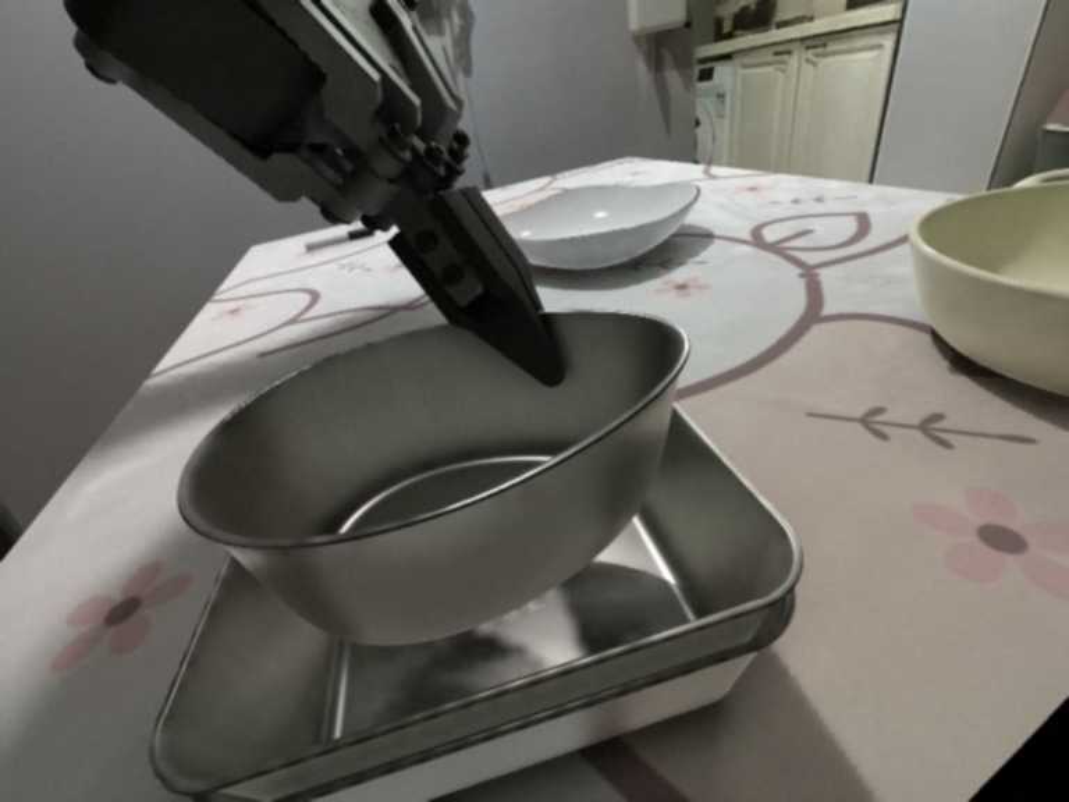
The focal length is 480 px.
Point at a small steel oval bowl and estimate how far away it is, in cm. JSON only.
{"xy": [437, 472], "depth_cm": 15.8}
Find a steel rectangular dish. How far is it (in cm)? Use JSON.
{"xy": [678, 688], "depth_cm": 10.6}
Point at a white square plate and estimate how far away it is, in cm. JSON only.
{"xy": [617, 215], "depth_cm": 52.3}
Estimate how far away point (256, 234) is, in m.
1.04
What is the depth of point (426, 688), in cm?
13.4
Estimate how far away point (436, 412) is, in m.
0.16
